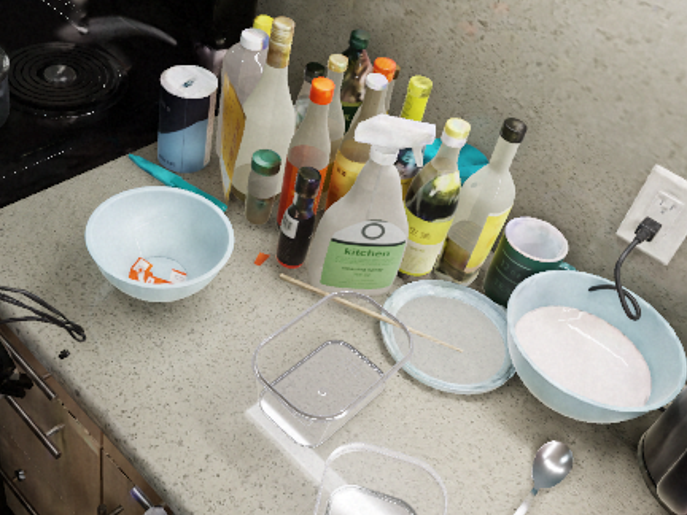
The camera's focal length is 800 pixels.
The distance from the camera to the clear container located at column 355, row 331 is 101.1 cm.
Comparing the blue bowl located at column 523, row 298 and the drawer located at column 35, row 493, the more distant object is the drawer.
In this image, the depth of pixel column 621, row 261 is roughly 97.8 cm.
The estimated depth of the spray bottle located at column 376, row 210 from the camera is 99.2 cm.
